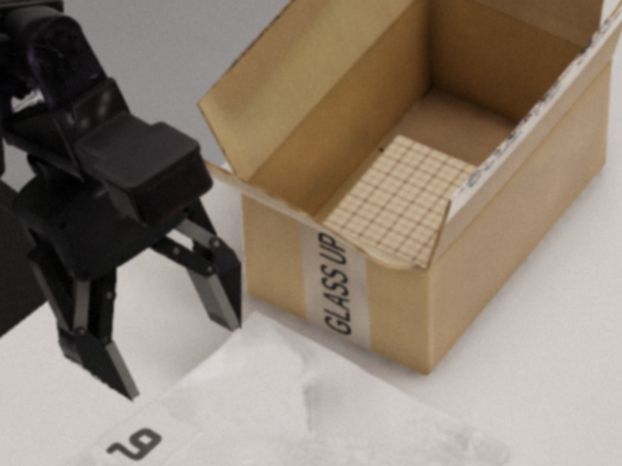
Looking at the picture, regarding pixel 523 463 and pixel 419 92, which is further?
pixel 419 92

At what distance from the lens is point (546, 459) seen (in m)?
2.485

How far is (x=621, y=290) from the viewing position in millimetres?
2580

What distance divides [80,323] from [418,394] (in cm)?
34.8

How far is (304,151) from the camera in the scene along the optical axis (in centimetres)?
257.4

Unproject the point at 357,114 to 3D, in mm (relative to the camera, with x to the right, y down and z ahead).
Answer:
(30, -77, 2623)

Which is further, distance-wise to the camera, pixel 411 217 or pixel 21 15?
pixel 411 217

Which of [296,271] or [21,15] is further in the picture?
[296,271]

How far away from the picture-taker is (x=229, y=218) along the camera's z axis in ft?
8.652

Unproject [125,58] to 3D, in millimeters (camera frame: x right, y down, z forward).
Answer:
(-180, -169, 3906)

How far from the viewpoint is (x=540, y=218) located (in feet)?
8.492

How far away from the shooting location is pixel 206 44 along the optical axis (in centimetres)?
391.5

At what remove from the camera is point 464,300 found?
2.531 metres

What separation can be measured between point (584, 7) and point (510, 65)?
8.9cm

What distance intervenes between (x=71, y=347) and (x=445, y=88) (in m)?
0.529

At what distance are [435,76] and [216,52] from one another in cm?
122.4

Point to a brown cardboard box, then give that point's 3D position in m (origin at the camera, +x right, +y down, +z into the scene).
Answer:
(408,76), at (0.065, -0.104, 2.669)

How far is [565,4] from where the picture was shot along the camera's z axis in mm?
2584
